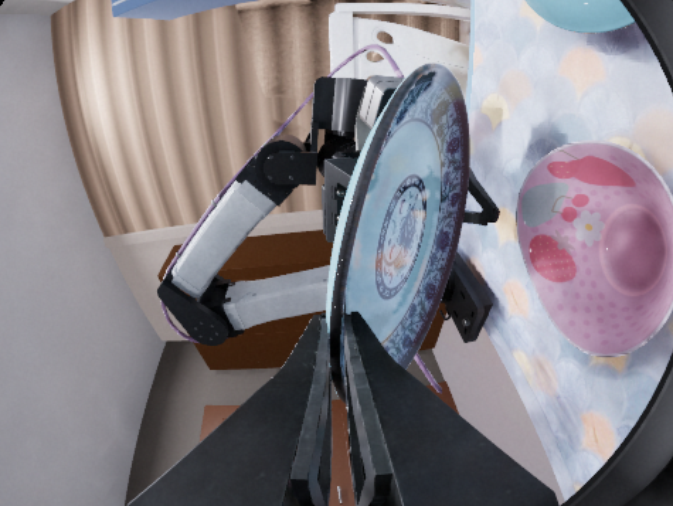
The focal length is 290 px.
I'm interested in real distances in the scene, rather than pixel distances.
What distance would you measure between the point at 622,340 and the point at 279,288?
382 millimetres

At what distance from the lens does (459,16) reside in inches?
20.37

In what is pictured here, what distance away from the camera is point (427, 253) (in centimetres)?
20.3

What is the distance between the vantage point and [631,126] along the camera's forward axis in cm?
12.5

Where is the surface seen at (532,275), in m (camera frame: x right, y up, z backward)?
(0.164, -0.018, -0.206)

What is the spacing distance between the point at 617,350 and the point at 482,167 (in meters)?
0.31

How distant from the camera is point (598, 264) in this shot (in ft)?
0.57

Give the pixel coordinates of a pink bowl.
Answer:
(590,200)

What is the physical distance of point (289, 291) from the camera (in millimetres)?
387

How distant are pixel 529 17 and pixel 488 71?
104 millimetres

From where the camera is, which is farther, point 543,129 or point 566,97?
point 543,129

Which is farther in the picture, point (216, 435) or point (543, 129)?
point (543, 129)

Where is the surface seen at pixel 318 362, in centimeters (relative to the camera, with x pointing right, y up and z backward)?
(-0.4, -2.4, -6.2)

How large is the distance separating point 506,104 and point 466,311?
277 millimetres

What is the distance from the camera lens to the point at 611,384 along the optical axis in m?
0.15

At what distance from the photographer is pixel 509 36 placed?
0.23 meters

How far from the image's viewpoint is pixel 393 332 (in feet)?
0.59

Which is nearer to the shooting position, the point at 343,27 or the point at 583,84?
the point at 583,84
